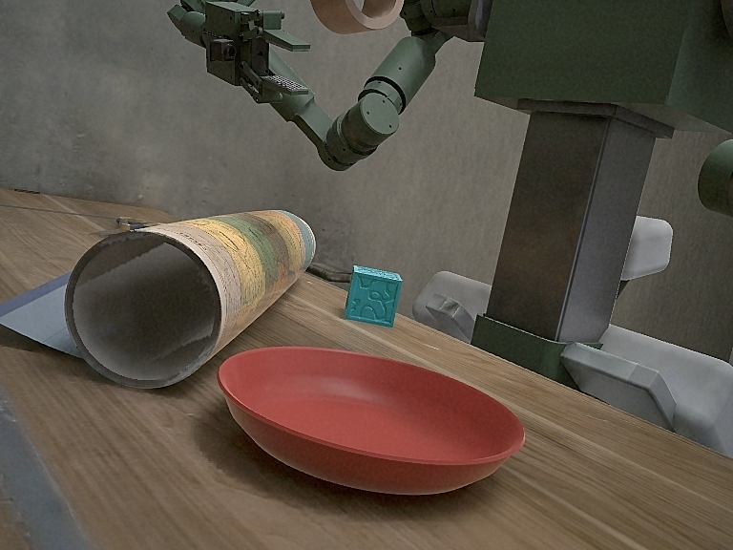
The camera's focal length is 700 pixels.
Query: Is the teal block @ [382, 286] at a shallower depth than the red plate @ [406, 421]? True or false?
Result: false
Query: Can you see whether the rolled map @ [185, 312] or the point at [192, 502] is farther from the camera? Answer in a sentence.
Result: That would be the rolled map @ [185, 312].
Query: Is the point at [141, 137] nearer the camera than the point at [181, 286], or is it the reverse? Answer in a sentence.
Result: Pretty sure it's the point at [181, 286].
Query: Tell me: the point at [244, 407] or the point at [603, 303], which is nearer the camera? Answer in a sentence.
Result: That would be the point at [244, 407].
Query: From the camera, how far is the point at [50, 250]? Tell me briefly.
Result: Around 76.7 cm.
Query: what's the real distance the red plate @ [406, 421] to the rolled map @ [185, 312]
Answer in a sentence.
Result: The distance is about 22.9 cm.
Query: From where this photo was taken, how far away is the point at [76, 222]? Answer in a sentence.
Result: The depth is 101.6 cm.
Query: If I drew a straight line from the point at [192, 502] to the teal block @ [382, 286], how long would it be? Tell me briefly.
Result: Somewhere around 44.2 cm.
